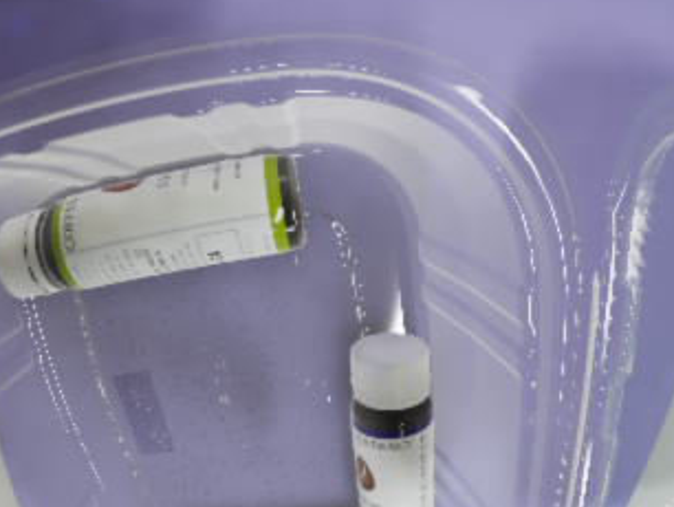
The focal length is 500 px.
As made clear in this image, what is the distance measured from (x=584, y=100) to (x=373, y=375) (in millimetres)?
102

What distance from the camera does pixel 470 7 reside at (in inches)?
4.87

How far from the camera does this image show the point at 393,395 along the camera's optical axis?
0.398ft

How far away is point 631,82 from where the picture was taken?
0.131 m

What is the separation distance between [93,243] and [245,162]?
0.039 metres

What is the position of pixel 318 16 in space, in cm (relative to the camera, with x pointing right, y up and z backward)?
(-0.6, 6.3, -12.2)

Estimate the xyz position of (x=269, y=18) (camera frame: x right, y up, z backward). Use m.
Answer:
(-0.019, 0.062, -0.121)

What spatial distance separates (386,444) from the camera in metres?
0.124

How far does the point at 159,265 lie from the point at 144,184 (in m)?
0.019

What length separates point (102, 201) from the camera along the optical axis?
0.350ft

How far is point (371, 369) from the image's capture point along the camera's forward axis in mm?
122

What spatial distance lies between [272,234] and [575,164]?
9.3 centimetres

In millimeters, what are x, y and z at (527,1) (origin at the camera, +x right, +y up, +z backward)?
(51, 75, -124)

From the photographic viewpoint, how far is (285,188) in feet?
0.352

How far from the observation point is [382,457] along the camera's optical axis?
0.126 meters

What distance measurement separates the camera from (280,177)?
0.108 m
